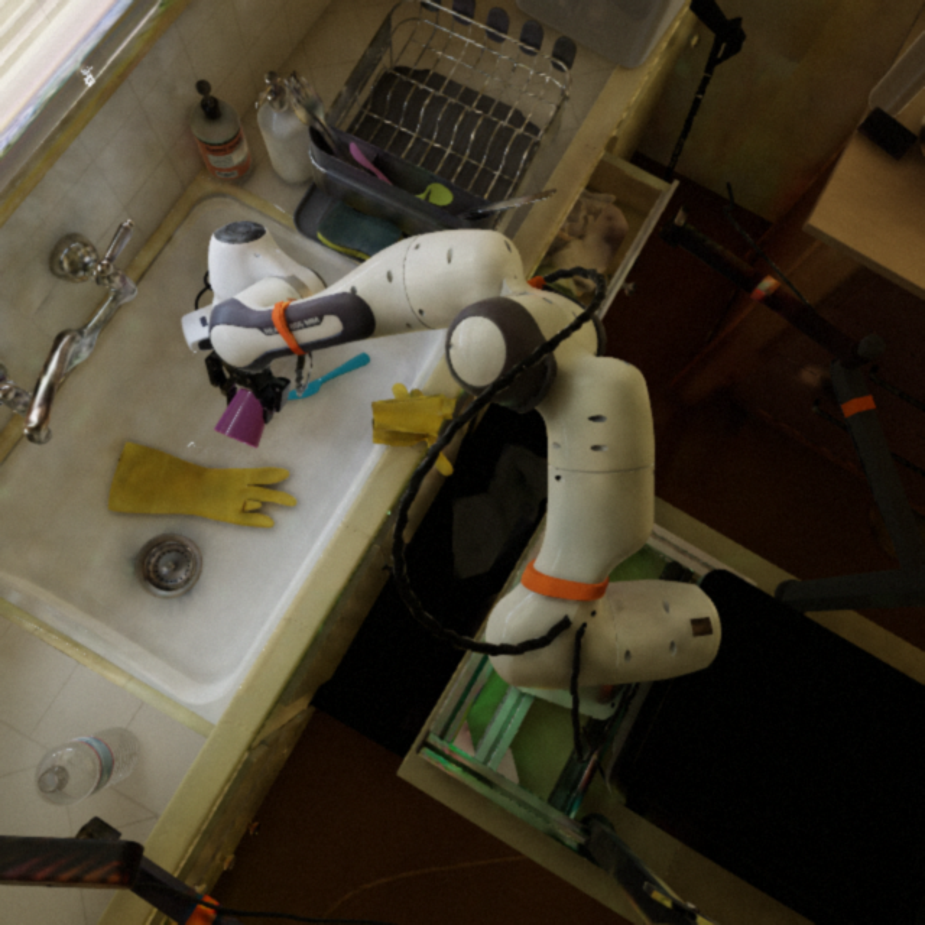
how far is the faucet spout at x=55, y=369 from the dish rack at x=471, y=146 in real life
735 mm
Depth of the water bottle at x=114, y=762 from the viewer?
881 mm
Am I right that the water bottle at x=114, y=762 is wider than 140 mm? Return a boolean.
false
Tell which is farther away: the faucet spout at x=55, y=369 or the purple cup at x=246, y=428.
the purple cup
